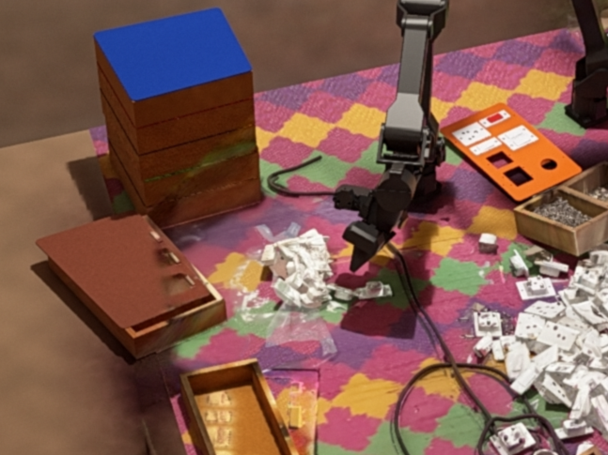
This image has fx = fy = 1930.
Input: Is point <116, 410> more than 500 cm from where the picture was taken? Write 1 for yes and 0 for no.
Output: 0
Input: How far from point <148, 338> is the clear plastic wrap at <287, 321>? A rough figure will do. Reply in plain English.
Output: About 23 cm, straight-line.
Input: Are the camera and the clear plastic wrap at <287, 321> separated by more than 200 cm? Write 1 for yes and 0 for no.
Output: 1
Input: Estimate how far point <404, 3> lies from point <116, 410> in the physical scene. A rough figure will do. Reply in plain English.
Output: I'd say 83 cm.
